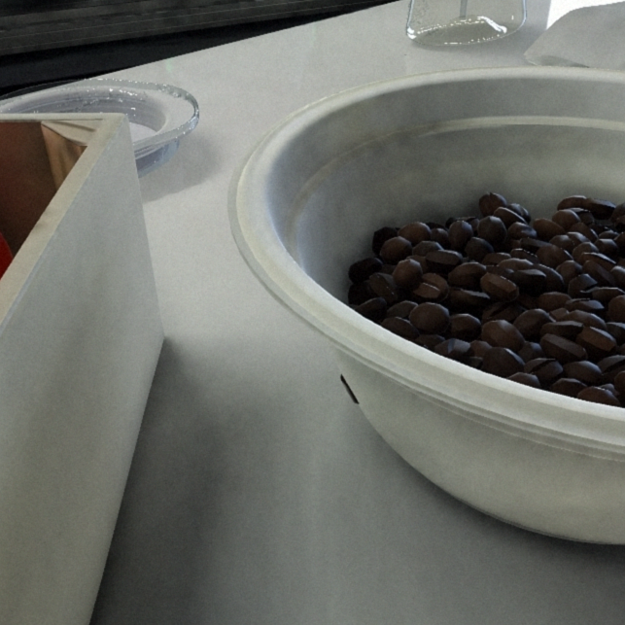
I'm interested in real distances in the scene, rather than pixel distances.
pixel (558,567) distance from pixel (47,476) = 96 mm
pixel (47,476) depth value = 117 mm
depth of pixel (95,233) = 144 mm
